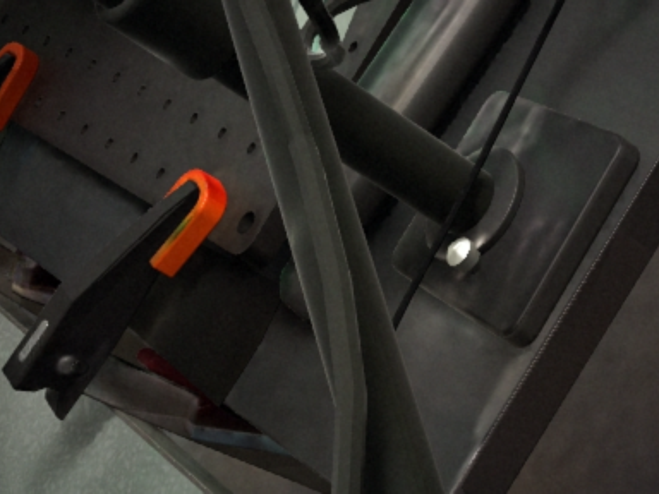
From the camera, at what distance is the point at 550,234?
85.5 cm

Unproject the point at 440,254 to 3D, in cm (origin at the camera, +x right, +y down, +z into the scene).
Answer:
(3.7, 0.3, 88.7)

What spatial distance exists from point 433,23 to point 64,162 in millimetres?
256

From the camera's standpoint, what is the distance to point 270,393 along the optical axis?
3.116 feet

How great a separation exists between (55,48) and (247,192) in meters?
0.207

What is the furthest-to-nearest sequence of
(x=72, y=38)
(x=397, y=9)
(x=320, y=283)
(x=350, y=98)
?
(x=72, y=38) → (x=397, y=9) → (x=350, y=98) → (x=320, y=283)

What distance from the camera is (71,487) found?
1.038 metres

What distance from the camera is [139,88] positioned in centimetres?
110.0

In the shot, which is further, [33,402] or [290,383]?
[33,402]

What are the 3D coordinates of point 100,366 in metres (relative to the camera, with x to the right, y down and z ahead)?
(-0.087, 0.045, 1.019)

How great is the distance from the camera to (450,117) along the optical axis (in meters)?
0.946

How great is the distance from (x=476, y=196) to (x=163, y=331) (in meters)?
0.190

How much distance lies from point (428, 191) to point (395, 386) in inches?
15.47

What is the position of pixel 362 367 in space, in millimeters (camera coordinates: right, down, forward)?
(6, 21, 464)

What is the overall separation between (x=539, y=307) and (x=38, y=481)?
28.7 cm

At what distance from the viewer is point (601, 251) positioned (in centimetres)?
84.9

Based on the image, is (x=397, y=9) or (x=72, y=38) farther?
(x=72, y=38)

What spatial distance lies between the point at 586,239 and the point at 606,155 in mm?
28

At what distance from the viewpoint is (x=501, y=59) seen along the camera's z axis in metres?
0.939

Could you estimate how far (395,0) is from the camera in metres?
0.985

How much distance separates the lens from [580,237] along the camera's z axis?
0.850 m

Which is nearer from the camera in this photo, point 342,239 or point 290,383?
point 342,239

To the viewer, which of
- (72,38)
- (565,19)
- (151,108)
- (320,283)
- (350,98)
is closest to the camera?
(320,283)
